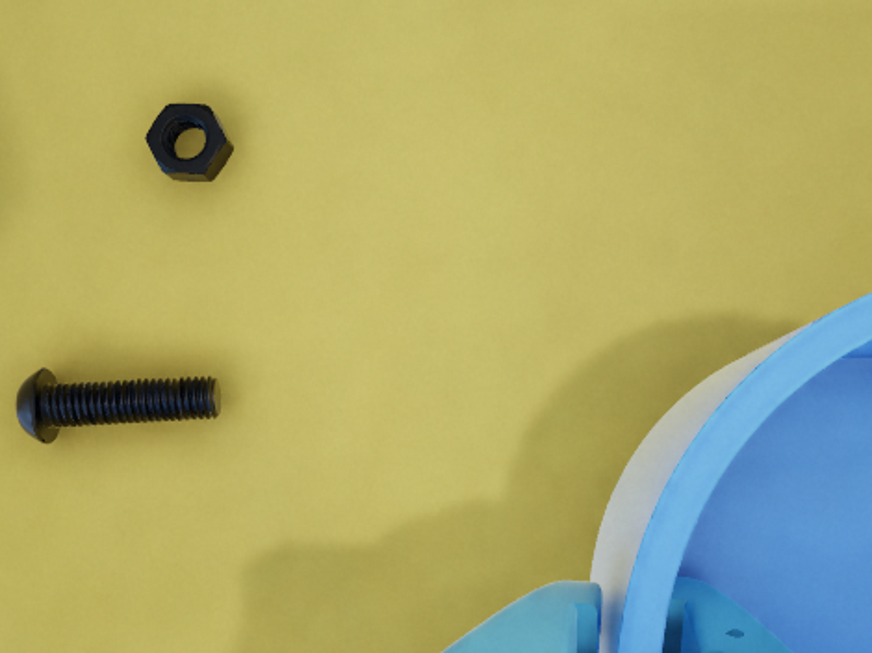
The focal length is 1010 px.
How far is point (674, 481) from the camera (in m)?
0.09
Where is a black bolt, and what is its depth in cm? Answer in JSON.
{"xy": [62, 407], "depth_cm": 17.8}
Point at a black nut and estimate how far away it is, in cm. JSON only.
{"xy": [210, 162], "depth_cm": 18.7}
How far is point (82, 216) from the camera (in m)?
0.19
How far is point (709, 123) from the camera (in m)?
0.20
